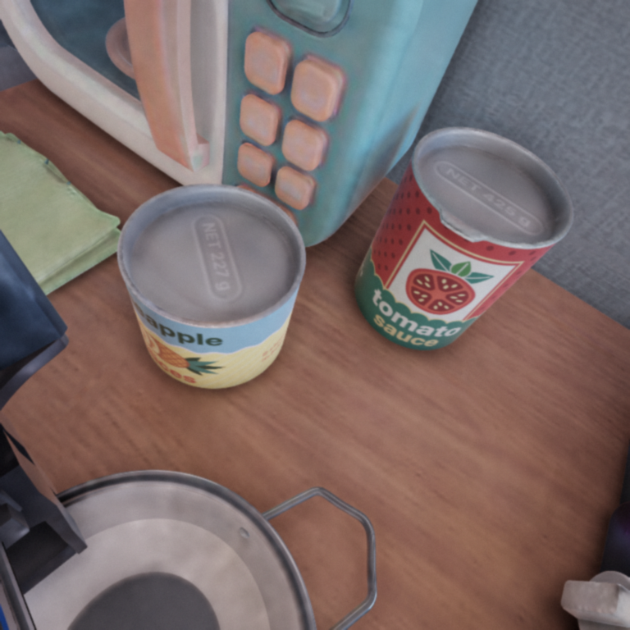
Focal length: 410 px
Next: depth of the tomato sauce can at (421, 279) minus depth of the surface at (17, 589). (in millimeters) Leave out the unit.
=> 93
Next: depth of the surface at (466, 525) minus depth of the surface at (383, 41). (in millimeters) Leave out the unit.
=> 42
Next: depth of the surface at (627, 325) minus depth of the surface at (70, 449). (in millimeters) Leave out the unit.
=> 100
Next: depth of the surface at (603, 519) minus depth of the surface at (340, 574). (in millimeters) Leave out the unit.
=> 31
what is distance between the tomato sauce can at (421, 279) and the surface at (383, 41)
(in millimeters) Leave out the unit.
=> 84
From the surface at (603, 519), how far is the surface at (17, 589) (millimeters)? Leave out the unit.
=> 214
